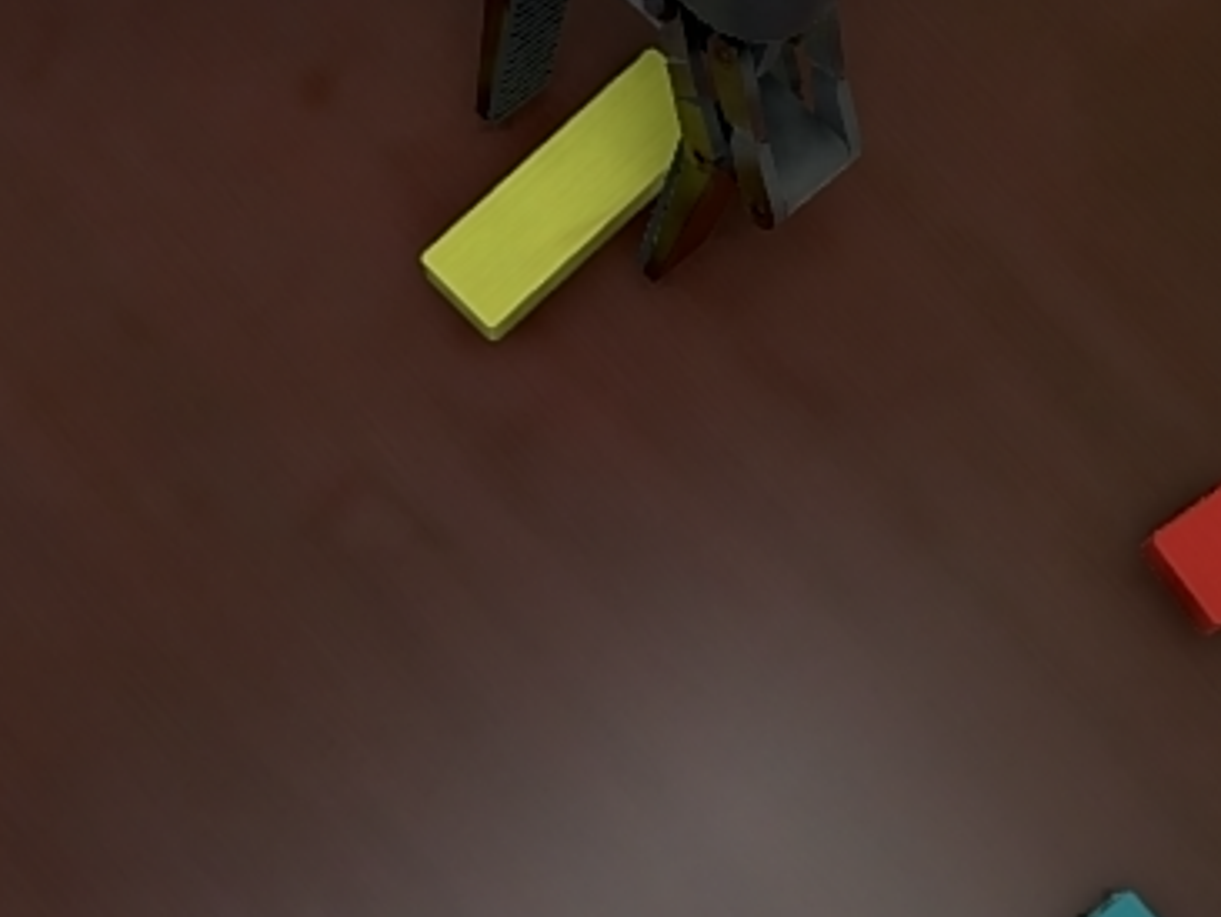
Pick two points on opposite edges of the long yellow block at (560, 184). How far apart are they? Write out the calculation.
Real size ≈ 3.0 cm
Endpoints: (534, 155), (607, 236)
Size in the image = √((607 - 534)² + (236 - 155)²) = 109 px
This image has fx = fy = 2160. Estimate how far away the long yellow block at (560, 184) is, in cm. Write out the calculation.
Distance from the camera = focal length × real size / size in the image = 2160 × 3.0 / 109 = 59.4 cm
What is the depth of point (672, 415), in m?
0.588
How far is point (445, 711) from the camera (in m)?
0.571
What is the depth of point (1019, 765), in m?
0.568
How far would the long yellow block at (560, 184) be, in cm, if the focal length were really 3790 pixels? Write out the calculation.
Distance from the camera = focal length × real size / size in the image = 3790 × 3.0 / 109 = 104.3 cm
